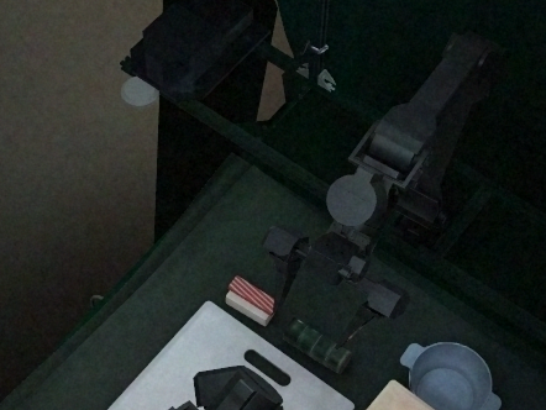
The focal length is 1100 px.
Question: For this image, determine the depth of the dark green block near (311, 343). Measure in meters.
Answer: 1.62m

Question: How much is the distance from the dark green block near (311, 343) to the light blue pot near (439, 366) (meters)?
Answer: 0.19m

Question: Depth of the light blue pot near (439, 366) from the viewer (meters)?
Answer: 1.63m

